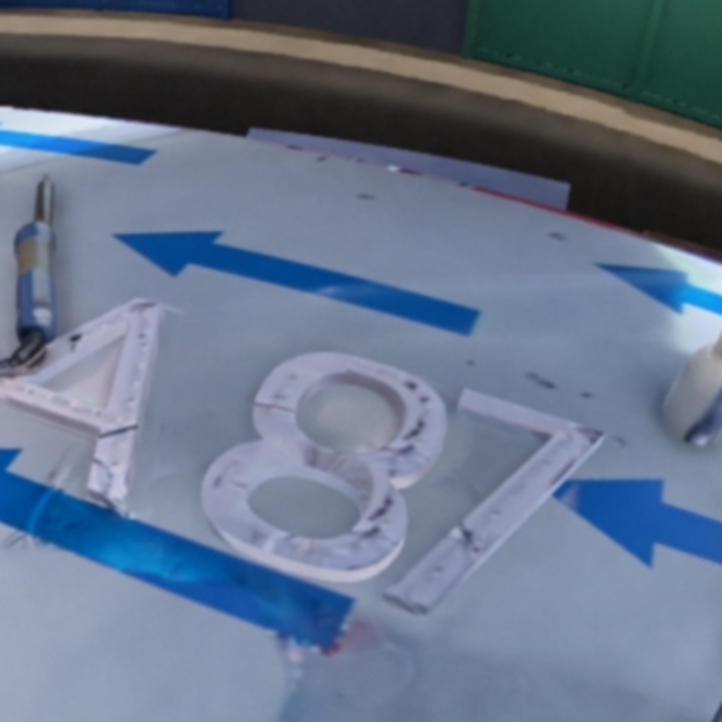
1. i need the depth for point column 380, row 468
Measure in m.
Estimated at 0.391 metres.
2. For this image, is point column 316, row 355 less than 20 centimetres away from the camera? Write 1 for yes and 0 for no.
0
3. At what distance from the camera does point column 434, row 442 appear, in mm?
Roughly 408 millimetres.
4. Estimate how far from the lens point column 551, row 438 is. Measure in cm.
Roughly 41.9 centimetres from the viewpoint.
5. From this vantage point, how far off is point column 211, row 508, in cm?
Looks like 36.2 centimetres.
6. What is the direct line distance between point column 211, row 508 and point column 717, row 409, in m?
Estimated: 0.289 metres.
